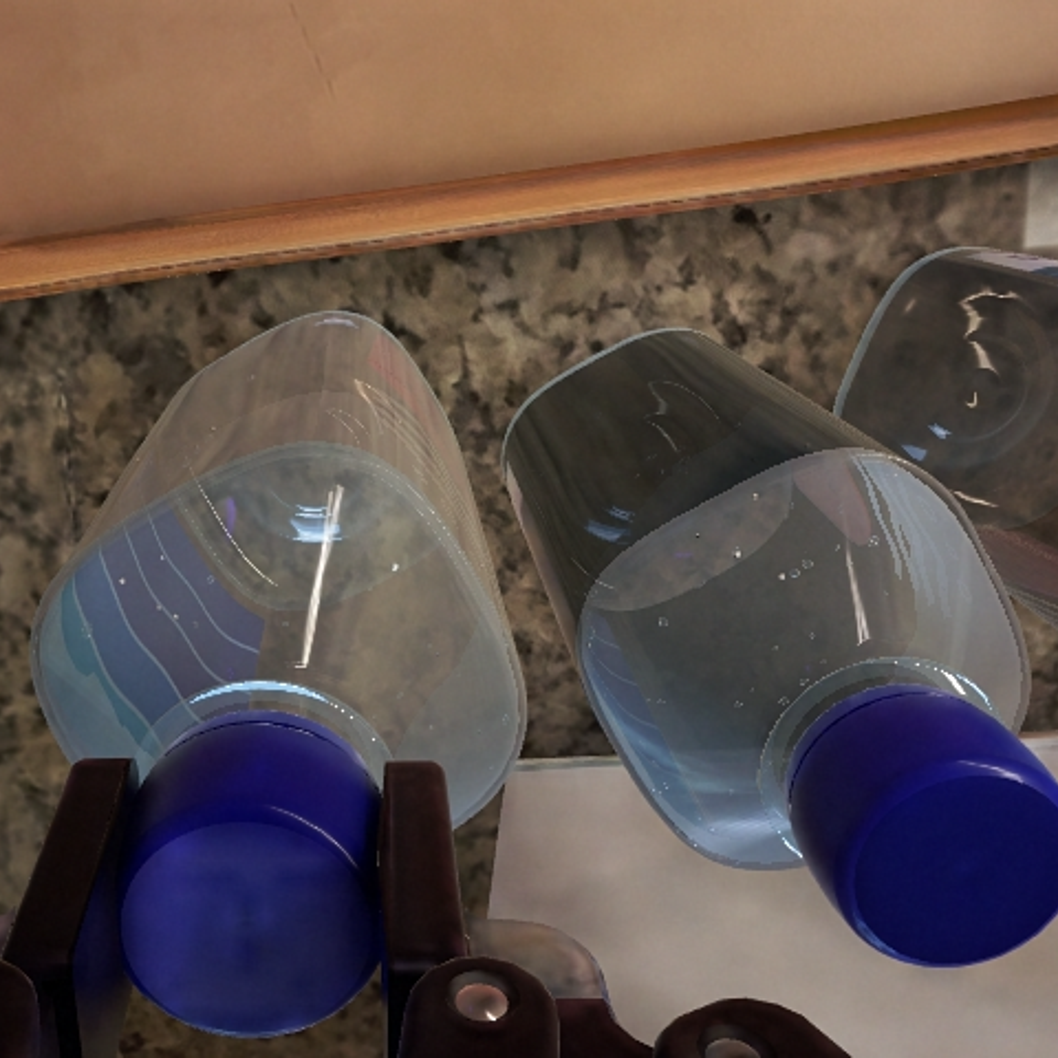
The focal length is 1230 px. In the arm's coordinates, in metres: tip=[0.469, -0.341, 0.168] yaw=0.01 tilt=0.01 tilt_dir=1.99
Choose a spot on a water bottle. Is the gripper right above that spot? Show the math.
Water bottle: pixel (660, 580)
Spot straight below the gripper: (314, 469)
Error right in the image ≈ 0.056 m
Error up in the image ≈ 0.012 m (as if seen from straight overhead; perspective puts the point's pixel below the landing spot)
Image right, in the arm's axes = (cos(yaw), sin(yaw)) = (cos(0.01), sin(0.01)) = (1.000, 0.010)
Image up, in the arm's axes = (-sin(yaw), cos(yaw)) = (-0.010, 1.000)
Move = error right * image right + error up * image up = 0.056 * (1.000, 0.010) + 0.012 * (-0.010, 1.000) = (0.056, 0.013) m
New position = tip + move = (0.469, -0.341) + (0.056, 0.013) = (0.525, -0.328) m
Distance to move = sqrt(0.056^2 + 0.013^2) = 0.057 m
Lined up (within 0.02 m)? 0.057 >= 0.02, so no
